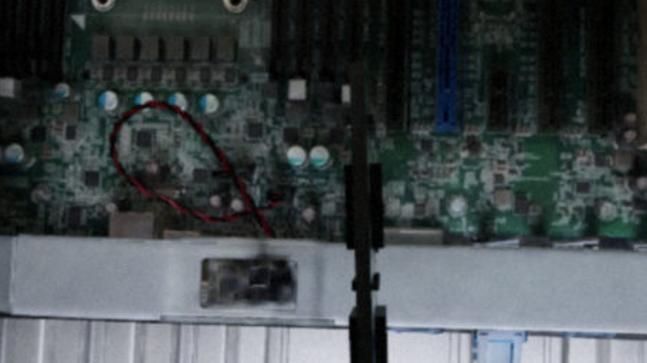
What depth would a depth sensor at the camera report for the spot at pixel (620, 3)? 30.6 cm
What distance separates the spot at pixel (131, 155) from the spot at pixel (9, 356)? 11.4 cm
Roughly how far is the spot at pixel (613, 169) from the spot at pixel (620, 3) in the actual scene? 6.8 cm
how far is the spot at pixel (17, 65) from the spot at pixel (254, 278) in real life 20.5 cm
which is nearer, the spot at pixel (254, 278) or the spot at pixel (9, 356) The spot at pixel (254, 278)
